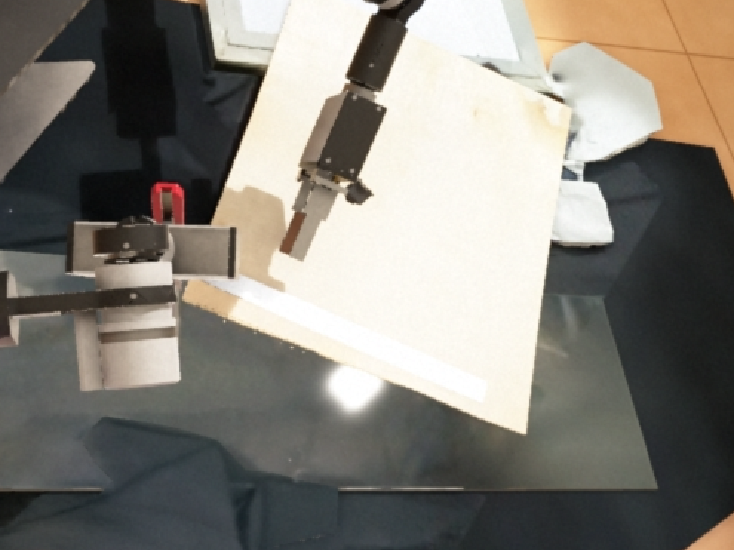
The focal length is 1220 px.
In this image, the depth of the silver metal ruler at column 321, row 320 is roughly 1.34 m.
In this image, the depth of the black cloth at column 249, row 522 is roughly 1.19 m.
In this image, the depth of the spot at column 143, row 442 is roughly 1.18 m.
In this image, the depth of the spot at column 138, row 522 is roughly 1.14 m.
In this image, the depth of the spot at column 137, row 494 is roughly 1.16 m.
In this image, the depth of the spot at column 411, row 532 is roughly 1.27 m.
